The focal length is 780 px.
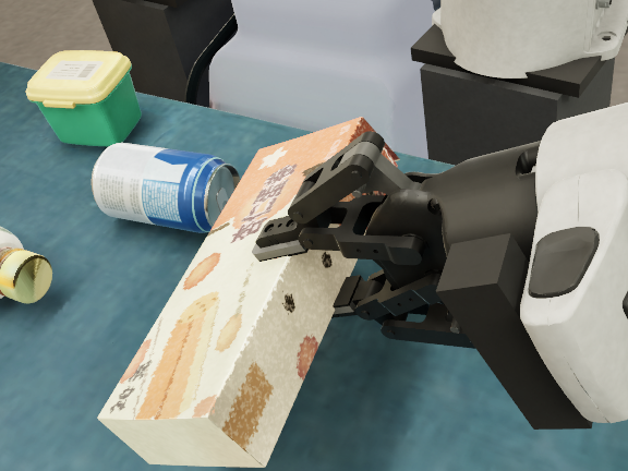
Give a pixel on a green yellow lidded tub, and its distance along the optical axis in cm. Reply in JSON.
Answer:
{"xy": [96, 89], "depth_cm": 71.2}

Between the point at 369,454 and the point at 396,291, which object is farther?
the point at 369,454

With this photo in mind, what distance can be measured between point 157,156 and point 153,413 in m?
0.29

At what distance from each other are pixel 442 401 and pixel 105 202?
0.32 metres

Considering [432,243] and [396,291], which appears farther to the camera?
[396,291]

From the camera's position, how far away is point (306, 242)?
0.40 m

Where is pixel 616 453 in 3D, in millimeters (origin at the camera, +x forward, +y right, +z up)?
(457, 176, -126)

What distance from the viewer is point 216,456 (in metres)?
0.39

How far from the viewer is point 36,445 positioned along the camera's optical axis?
53.2 cm

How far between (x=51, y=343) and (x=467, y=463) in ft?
1.06

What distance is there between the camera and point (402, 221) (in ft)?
1.21

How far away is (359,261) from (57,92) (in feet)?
1.09

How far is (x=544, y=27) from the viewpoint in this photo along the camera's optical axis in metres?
0.69

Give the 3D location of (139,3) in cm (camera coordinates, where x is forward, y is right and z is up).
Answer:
(98.1, -21.9, 28.9)

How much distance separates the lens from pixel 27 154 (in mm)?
786

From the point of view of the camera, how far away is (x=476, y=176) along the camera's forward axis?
13.59 inches

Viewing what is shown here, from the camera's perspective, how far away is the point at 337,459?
485mm

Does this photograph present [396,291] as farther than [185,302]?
No
